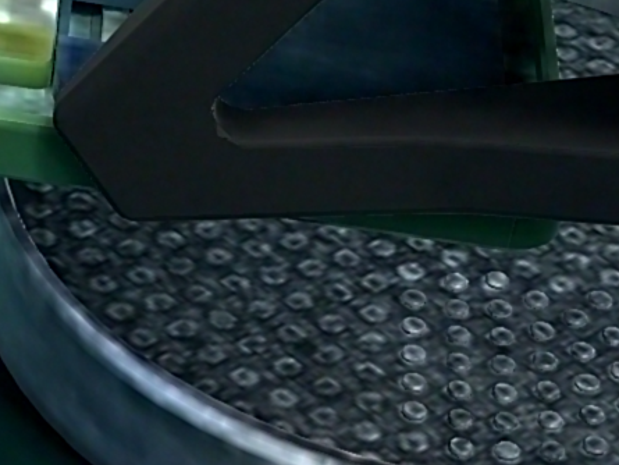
The distance between the camera and pixel (32, 446) comes out to 406 millimeters.
Of pixel (522, 198) and pixel (120, 220), the one sitting further away is pixel (120, 220).
Looking through the camera, pixel (142, 245) is about 422 millimeters away.
Measured from the camera, pixel (348, 41) is 358 millimeters away.
Measured from the camera, pixel (70, 355) is 398 millimeters away.
